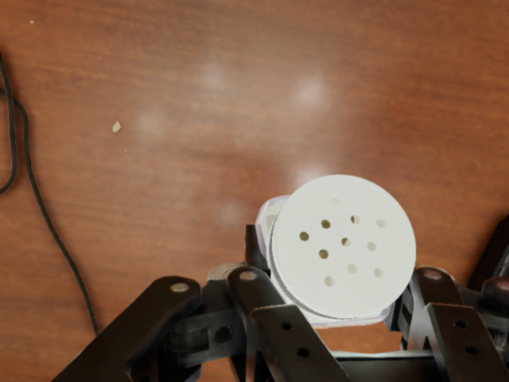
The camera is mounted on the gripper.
How far away along the pointing direction is the cable from the gripper fingertips? Tell me briefly.

6.1 inches along the approach axis.

Please say whether the cable lies to the right of the robot's hand. Reply YES or NO.

NO

